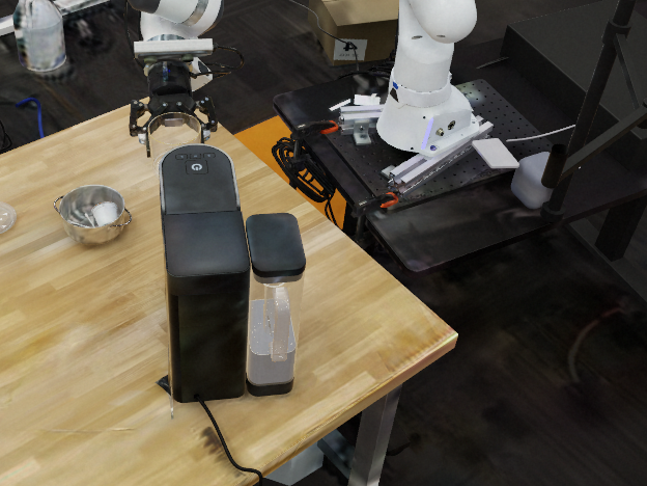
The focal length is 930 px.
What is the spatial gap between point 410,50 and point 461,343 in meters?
1.085

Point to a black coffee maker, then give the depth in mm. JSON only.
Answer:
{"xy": [209, 287], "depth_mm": 1331}

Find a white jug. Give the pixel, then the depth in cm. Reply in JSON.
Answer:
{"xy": [44, 34], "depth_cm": 324.5}

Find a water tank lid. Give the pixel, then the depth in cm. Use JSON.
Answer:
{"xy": [275, 246], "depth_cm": 136.2}

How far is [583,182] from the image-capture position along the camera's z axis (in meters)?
2.000

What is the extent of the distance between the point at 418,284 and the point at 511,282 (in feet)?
0.948

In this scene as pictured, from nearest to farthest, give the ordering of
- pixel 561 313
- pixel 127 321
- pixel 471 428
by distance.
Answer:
pixel 127 321
pixel 471 428
pixel 561 313

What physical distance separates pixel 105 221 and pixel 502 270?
1458 mm

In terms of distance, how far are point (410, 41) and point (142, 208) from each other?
0.618 m

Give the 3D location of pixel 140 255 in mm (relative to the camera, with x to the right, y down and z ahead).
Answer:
(-345, 24, 1747)

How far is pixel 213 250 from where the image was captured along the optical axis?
1346mm

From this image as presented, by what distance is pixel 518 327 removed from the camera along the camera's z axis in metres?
2.683

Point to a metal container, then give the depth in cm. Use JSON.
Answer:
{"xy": [84, 203], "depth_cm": 181.3}

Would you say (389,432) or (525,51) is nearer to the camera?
(389,432)

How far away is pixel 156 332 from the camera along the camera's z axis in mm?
1621

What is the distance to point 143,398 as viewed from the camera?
1523 millimetres

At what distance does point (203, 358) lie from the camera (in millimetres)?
1445

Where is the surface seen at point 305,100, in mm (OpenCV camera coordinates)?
(-41, -326, 2118)

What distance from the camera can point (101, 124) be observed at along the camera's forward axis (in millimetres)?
2013

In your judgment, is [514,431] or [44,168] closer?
[44,168]

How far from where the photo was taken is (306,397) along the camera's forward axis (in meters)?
1.552
